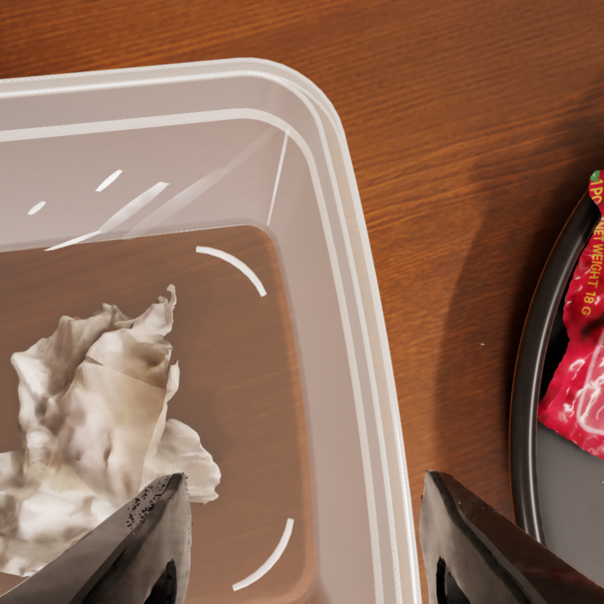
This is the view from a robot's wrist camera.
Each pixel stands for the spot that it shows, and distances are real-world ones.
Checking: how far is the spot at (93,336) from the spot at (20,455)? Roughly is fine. That's roughly 5 cm.
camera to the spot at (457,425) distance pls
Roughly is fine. Maybe 21 cm.
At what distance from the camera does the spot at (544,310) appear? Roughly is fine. About 19 cm from the camera.
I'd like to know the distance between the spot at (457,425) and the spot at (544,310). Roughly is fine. My estimate is 6 cm.
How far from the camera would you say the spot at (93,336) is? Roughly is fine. 19 cm, roughly.
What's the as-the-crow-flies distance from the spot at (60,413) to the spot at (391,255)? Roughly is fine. Around 15 cm.
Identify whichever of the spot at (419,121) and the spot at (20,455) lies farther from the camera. It would be the spot at (419,121).
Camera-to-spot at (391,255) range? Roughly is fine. Estimated at 21 cm.
